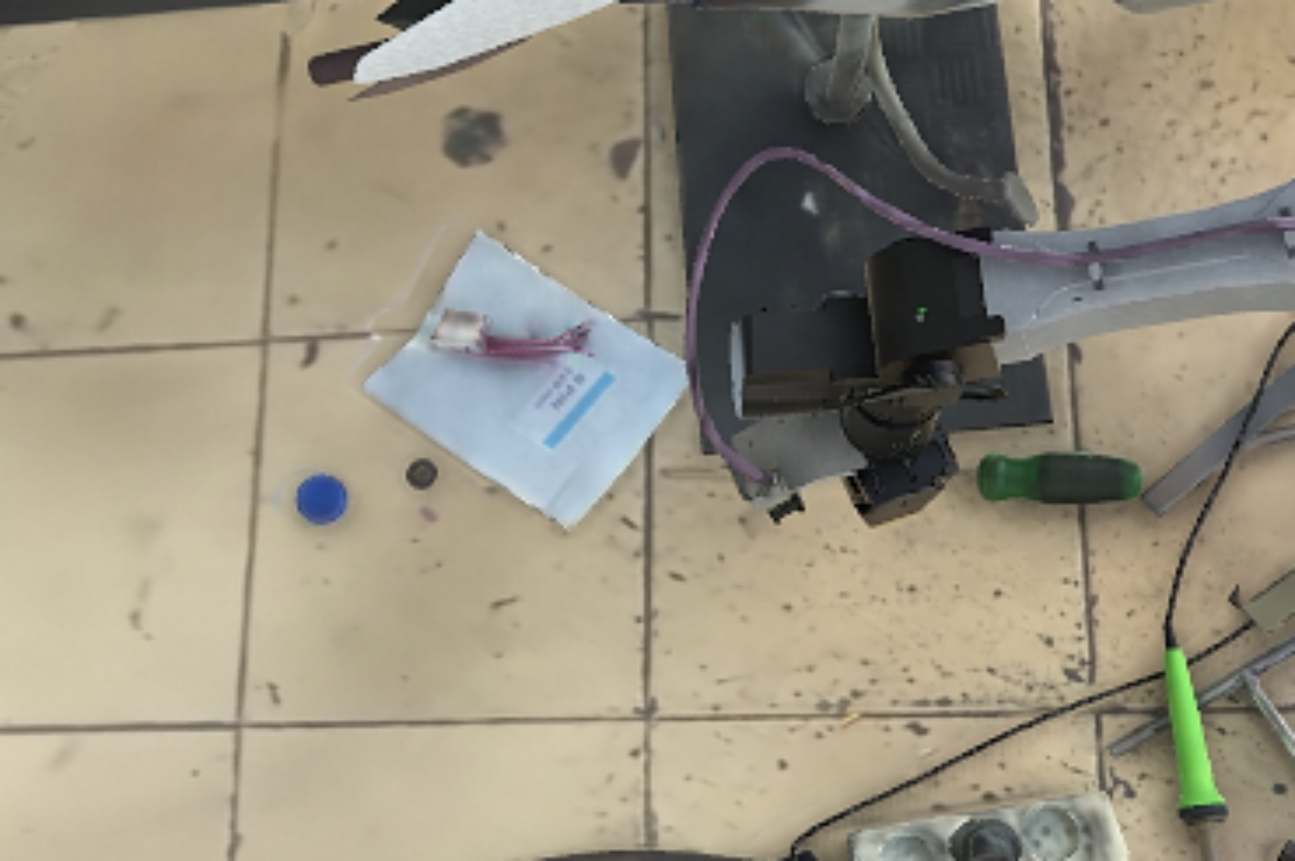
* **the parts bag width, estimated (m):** 0.2
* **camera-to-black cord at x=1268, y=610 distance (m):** 1.2
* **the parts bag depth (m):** 1.4
